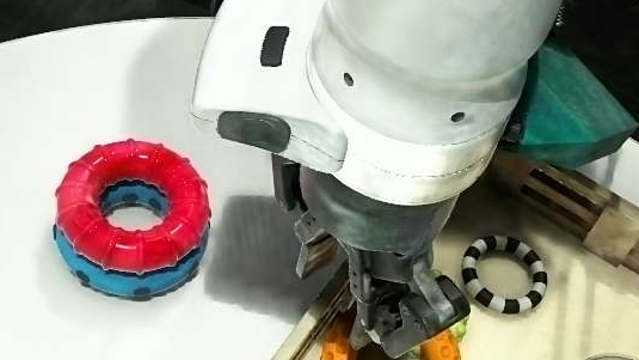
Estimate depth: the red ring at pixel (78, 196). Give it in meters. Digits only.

0.729

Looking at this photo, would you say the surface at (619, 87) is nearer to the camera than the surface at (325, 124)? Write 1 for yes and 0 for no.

0

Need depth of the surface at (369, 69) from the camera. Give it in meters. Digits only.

0.439

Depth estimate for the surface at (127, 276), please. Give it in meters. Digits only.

0.737

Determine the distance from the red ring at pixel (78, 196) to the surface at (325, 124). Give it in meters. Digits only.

0.299

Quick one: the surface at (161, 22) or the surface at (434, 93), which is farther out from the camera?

surface at (161, 22)

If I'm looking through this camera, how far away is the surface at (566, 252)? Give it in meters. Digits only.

0.839

